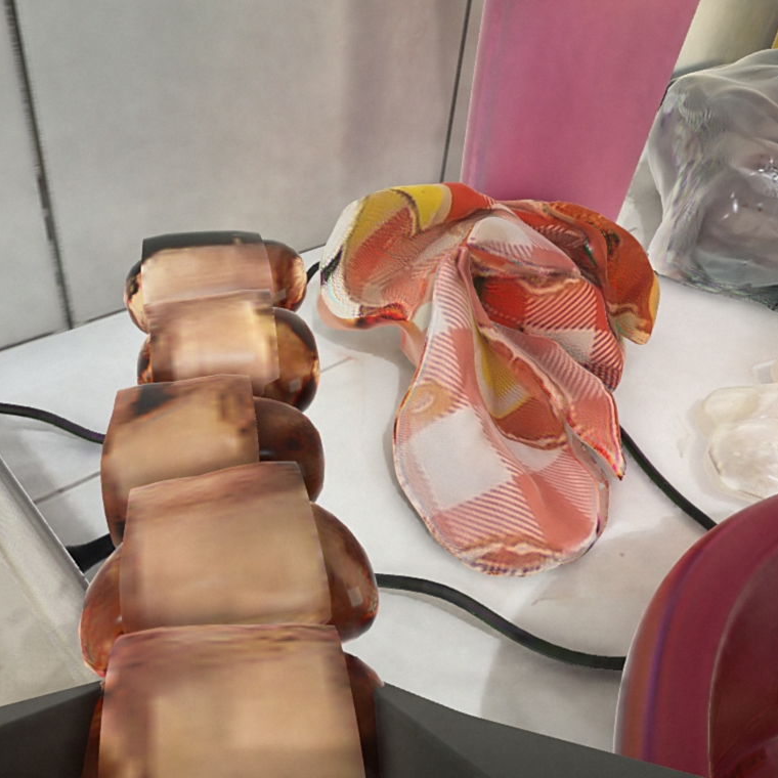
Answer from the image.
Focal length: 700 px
Could you estimate how far the thin black power cord at (434,587) is from the fingertips of the gripper? A rough figure will do. Answer: 7 inches
